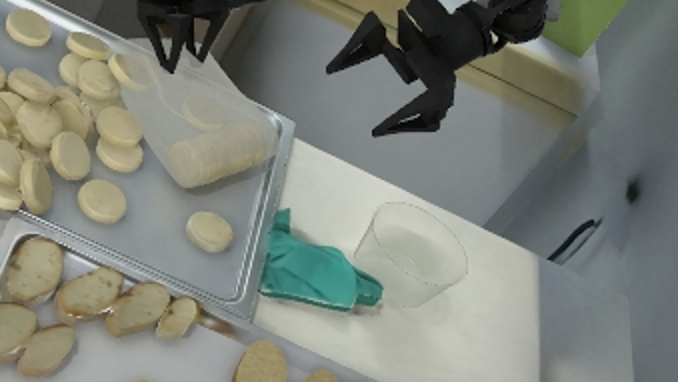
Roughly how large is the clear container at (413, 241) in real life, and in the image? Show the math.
Physical size ≈ 12.0 cm
Opposite edges: (372, 212), (441, 291)
Size in the image = √((441 − 372)² + (291 − 212)²) = 105 px
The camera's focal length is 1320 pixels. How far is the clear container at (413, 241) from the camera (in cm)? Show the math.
Distance from the camera = focal length × physical size / size in the image = 1320 × 12.0 / 105 = 150.9 cm
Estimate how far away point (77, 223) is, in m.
1.39
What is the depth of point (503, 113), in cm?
205.6
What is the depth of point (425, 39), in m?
1.42
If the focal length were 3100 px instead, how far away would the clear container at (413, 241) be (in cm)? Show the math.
Distance from the camera = focal length × physical size / size in the image = 3100 × 12.0 / 105 = 354.3 cm
